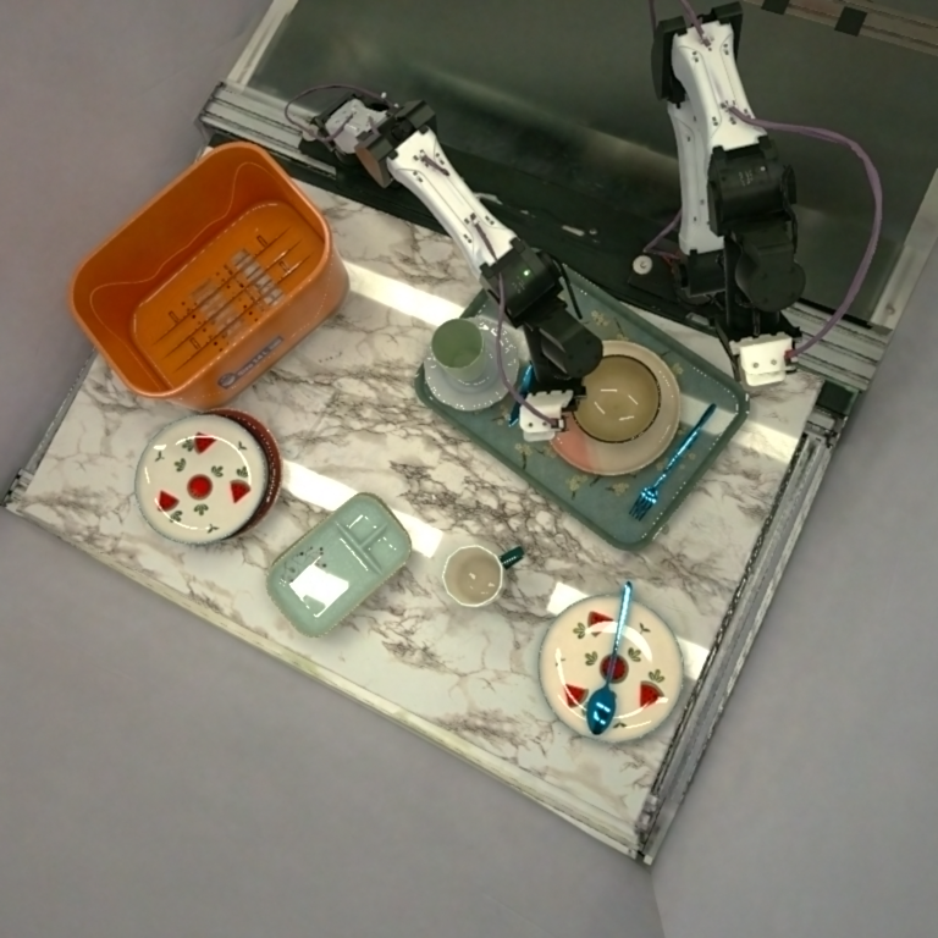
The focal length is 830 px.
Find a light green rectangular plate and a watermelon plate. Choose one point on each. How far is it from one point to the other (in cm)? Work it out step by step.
Light green rectangular plate: at (323, 584), depth ≈ 126.4 cm
Watermelon plate: at (562, 662), depth ≈ 121.1 cm
Gap in the image plane ≈ 37.2 cm
Depth gap = 126.4 - 121.1 = 5.3 cm
Straight-line distance = √(gap in the image plane² + depth gap²) = √(37.2² + 5.3²) = 37.6 cm
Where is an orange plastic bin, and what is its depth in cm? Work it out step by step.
Pixel: (172, 237)
Edge pixels: (113, 369), (310, 200)
Span in pixels = √((310 - 113)² + (369 - 200)²) = 260 px
Physical span ≈ 38.8 cm
Distance = focal length · physical span / span in pixels = 830 · 38.8 / 260 = 123.9 cm
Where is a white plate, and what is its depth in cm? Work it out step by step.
Pixel: (193, 458)
Edge pixels: (152, 527), (247, 431)
Span in pixels = √((247 - 152)² + (527 - 431)²) = 135 px
Physical span ≈ 20.6 cm
Distance = focal length · physical span / span in pixels = 830 · 20.6 / 135 = 126.7 cm
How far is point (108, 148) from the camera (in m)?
1.329
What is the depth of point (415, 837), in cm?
85.1
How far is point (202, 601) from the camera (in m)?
1.317
